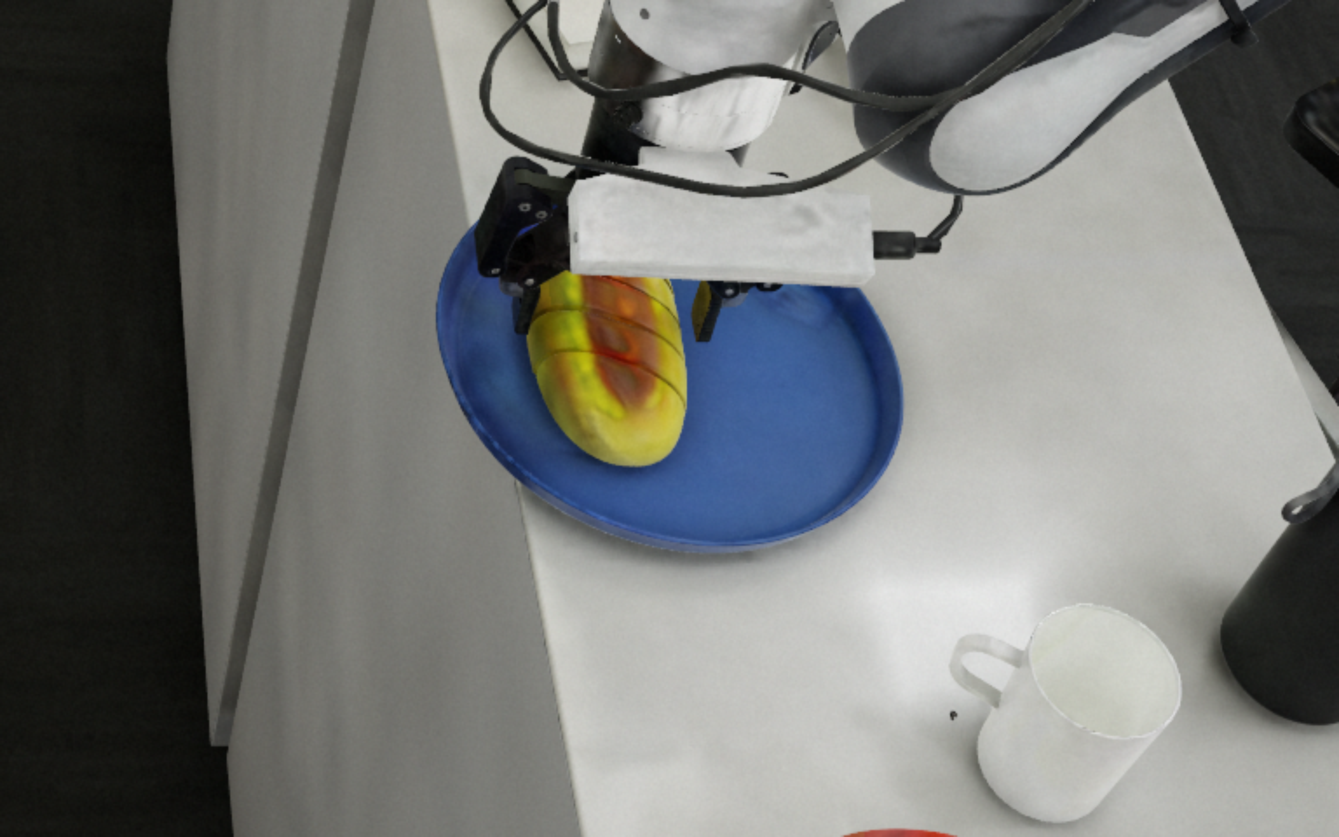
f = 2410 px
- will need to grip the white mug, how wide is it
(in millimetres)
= 100
